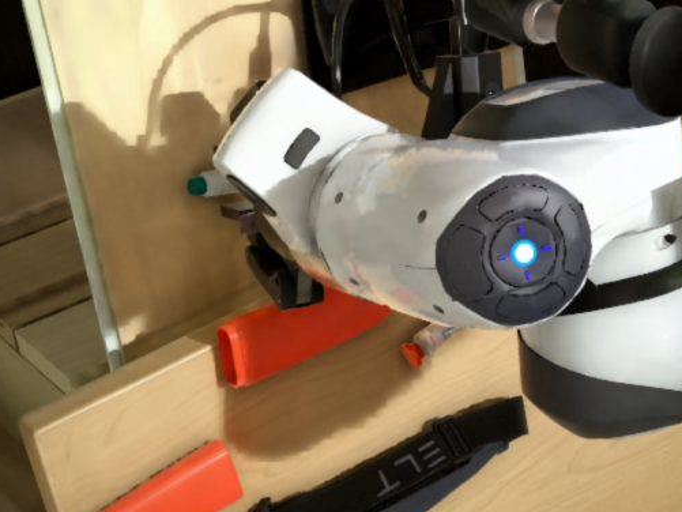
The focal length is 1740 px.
1. Is point (272, 106) nearer to the camera than point (89, 410), or the other way round?
point (272, 106)
2. Find the distance between point (89, 410) and point (678, 313).
35.9 cm
3. Is the separation between point (678, 313) and the camera under 60 cm?
no
4. In this picture, how far from the camera is point (502, 44)?
119.8 cm
5. Quick one: depth of point (290, 390)?
109.8 cm
6. Estimate the true distance between point (305, 347) and point (451, 100).
20.3 cm
